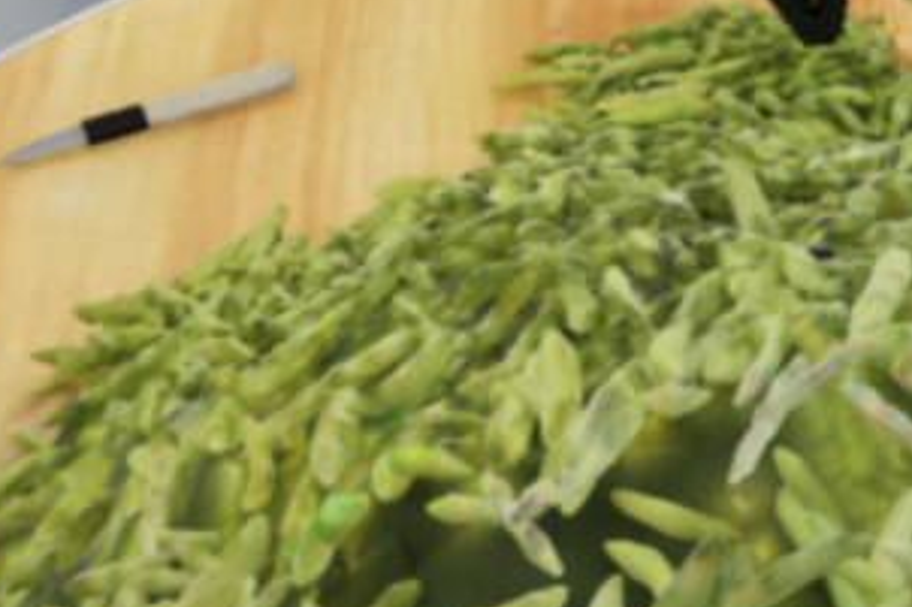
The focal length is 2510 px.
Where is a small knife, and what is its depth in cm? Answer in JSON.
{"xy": [107, 131], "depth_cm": 129.2}
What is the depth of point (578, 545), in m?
0.817
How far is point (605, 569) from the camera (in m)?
0.808
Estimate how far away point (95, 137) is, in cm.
128.9
